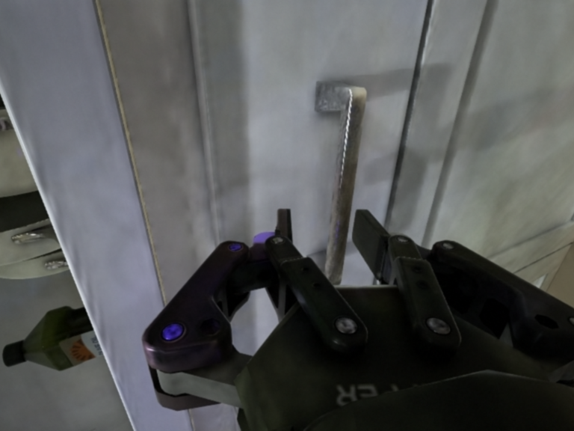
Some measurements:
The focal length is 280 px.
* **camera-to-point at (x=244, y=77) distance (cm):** 15.4
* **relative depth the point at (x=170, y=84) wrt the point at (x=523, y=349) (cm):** 6.6
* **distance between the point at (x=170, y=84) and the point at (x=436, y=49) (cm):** 19.3
